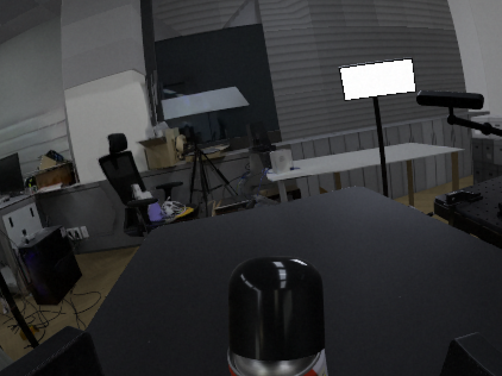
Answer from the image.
(1) How close are the fingertips to the black can lid at (293, 324), distance-wise (cm)?
Solution: 5.8 cm
(2) How far ahead of the fingertips is point (376, 308), measured along the gripper's pointing direction (cm)?
Solution: 26.6 cm
(3) Which way is point (376, 308) from the fingertips, left or right, and how far (cm)?
Solution: Right 12.3 cm
(4) I'm aiming for point (148, 332): left or right from here?
Solution: Left
(5) How much reach is still needed along the approach axis to get level with point (148, 332) (cm)?
Solution: 26.6 cm
